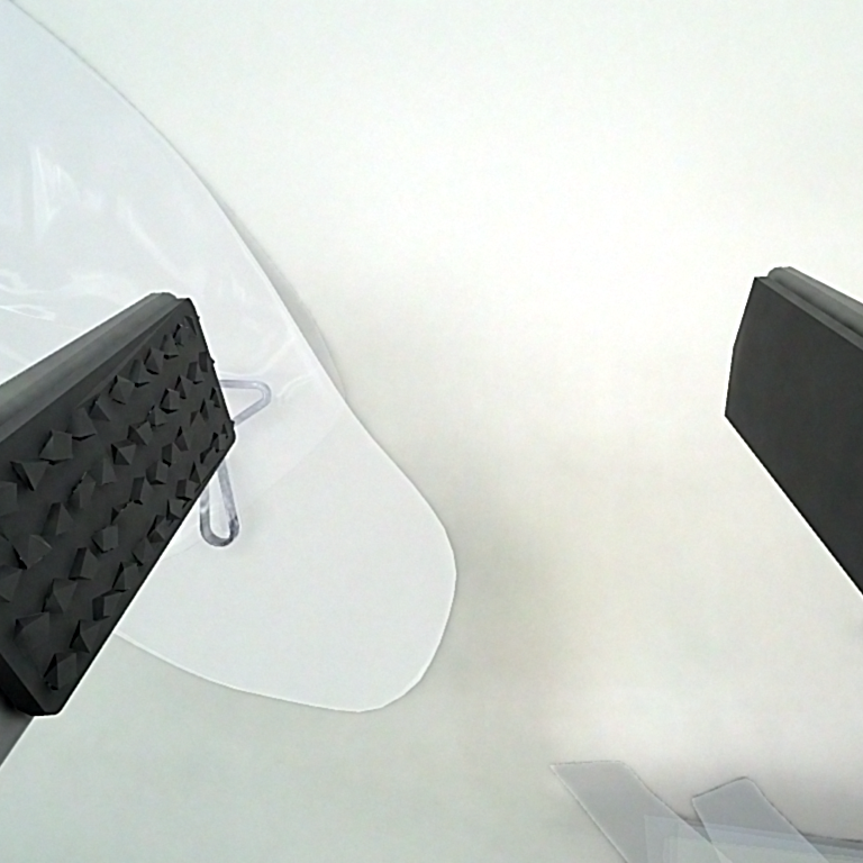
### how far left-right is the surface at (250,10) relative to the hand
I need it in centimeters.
6.6 left

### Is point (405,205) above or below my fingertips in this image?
above

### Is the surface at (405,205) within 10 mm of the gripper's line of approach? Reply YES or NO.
NO

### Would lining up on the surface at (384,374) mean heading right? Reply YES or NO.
NO

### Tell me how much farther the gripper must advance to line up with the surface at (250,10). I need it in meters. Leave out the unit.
0.134

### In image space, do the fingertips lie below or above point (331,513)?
above

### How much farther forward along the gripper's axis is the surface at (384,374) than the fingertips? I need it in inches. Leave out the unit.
3.9

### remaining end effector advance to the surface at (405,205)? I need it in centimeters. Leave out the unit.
11.6

